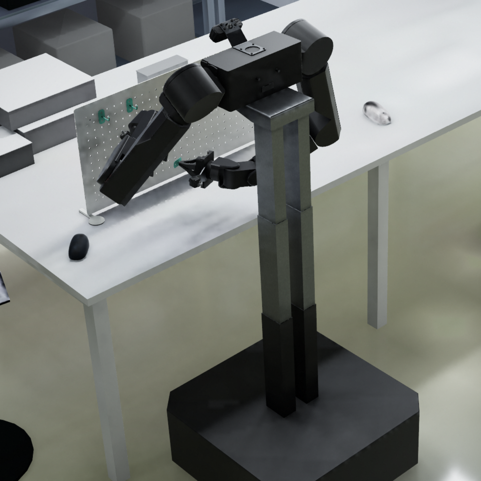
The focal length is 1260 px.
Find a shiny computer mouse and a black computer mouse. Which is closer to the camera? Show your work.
Shiny computer mouse: at (380, 116), depth ≈ 429.0 cm
Black computer mouse: at (78, 239), depth ≈ 370.2 cm
Depths: 370.2 < 429.0
Answer: black computer mouse
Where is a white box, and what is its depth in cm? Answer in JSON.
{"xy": [39, 96], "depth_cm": 423.9}
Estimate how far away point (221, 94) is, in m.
3.234
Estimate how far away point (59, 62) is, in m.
4.461
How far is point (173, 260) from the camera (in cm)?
366.7
